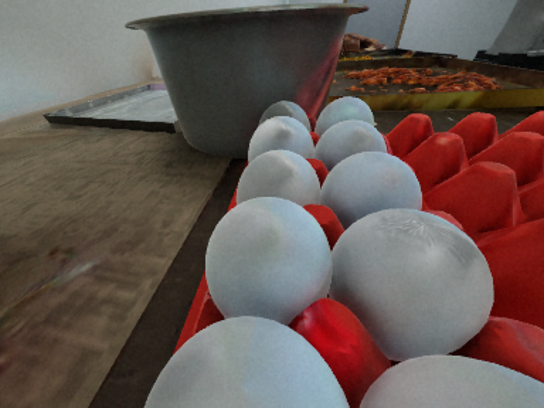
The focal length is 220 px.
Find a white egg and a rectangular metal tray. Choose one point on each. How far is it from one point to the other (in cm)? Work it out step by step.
White egg: at (281, 274), depth ≈ 5.8 cm
Rectangular metal tray: at (148, 109), depth ≈ 47.2 cm
Gap in the image plane ≈ 31.6 cm
Depth gap = 47.2 − 5.8 = 41.4 cm
Distance = √(gap in the image plane² + depth gap²) = √(31.6² + 41.4²) = 52.1 cm
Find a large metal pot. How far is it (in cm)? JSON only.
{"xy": [213, 57], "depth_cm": 18.2}
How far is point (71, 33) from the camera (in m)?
0.73
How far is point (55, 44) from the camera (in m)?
0.69
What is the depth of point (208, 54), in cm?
18.1
